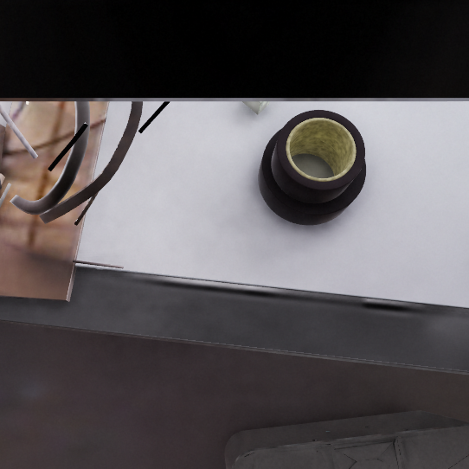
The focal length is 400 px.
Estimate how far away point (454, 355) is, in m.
0.233
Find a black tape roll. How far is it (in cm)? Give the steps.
Position in the image: (344, 142)
Edge pixels: (303, 202), (333, 112)
Size in the image = sqrt((333 - 303)^2 + (202 - 112)^2) = 95 px
Real size ≈ 5.1 cm
Depth = focal length * real size / size in the image = 400 * 5.1 / 95 = 21.5 cm
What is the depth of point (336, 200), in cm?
22.9
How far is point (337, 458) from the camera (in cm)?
71.7
